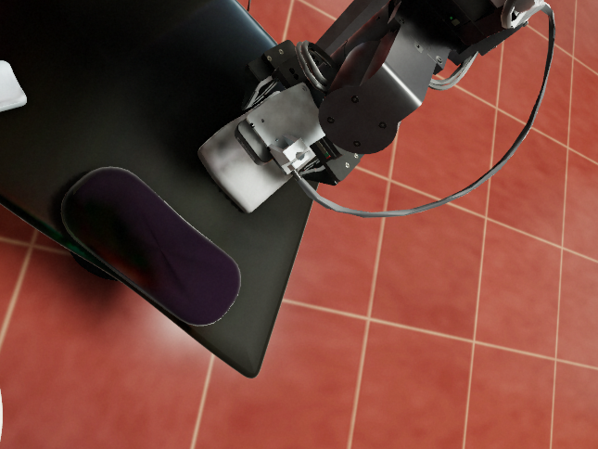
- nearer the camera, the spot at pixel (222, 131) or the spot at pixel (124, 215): The spot at pixel (124, 215).
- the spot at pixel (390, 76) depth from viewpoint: 9.8 inches.
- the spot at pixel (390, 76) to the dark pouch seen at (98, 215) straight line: 11.2 inches.
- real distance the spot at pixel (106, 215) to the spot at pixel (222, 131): 6.4 inches.
